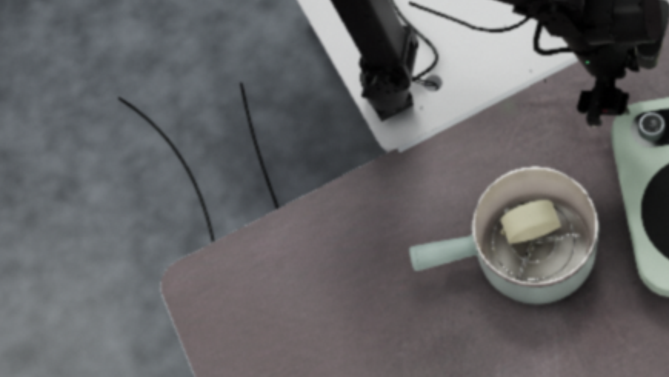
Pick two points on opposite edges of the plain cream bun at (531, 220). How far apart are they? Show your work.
Physical size ≈ 7.5 cm
Endpoints: (501, 230), (556, 212)
Size in pixels = √((556 - 501)² + (230 - 212)²) = 58 px
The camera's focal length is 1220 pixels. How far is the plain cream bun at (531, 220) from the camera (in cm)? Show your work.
Distance = focal length · physical size / size in pixels = 1220 · 7.5 / 58 = 157.8 cm
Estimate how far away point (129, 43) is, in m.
2.683
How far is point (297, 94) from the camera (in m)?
2.583
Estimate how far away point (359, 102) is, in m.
1.705
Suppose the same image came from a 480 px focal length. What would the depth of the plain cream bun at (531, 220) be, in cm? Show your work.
Distance = focal length · physical size / size in pixels = 480 · 7.5 / 58 = 62.1 cm
